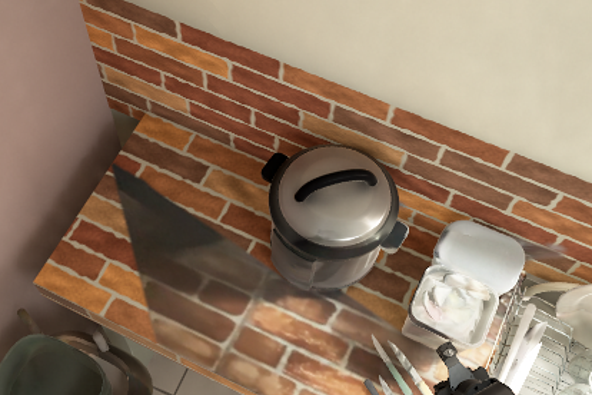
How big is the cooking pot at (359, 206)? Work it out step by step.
Actual span ≈ 30.5 cm
Edge pixels: (328, 144), (344, 287)
Span in pixels = √((344 − 328)² + (287 − 144)²) = 144 px
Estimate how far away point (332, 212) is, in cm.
140.1
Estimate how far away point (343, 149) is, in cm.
147.4
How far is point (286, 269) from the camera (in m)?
1.549
